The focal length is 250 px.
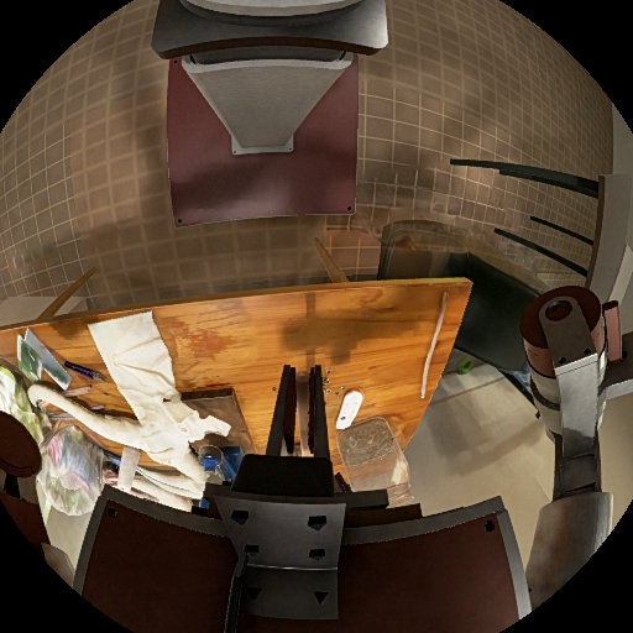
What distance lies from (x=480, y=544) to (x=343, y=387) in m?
0.43

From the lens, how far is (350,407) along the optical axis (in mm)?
484

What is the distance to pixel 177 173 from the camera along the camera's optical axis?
0.58 m

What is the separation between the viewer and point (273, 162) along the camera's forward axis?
634 millimetres

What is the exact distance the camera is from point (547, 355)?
4.74 inches

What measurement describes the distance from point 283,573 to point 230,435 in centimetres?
47.8

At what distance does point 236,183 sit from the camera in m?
0.64

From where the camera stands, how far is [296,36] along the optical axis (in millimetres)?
82

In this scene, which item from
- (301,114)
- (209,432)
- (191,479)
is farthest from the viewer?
(191,479)

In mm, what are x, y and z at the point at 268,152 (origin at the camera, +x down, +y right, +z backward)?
(-475, -138, -615)

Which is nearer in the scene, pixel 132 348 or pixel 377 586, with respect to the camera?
pixel 377 586

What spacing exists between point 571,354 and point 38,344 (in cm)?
71.6

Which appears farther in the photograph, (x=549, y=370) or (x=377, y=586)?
(x=549, y=370)

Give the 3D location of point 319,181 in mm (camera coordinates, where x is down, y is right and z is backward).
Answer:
(-411, 9, -689)

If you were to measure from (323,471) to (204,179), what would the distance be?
0.78 meters

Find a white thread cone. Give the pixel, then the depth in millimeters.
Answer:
[127,453], 434 millimeters

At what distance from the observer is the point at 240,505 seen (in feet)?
0.13

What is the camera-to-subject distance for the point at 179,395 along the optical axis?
0.39 meters

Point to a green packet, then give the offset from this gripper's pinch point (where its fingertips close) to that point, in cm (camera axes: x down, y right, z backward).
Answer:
(37, 367), offset (7.4, -59.2, -14.9)
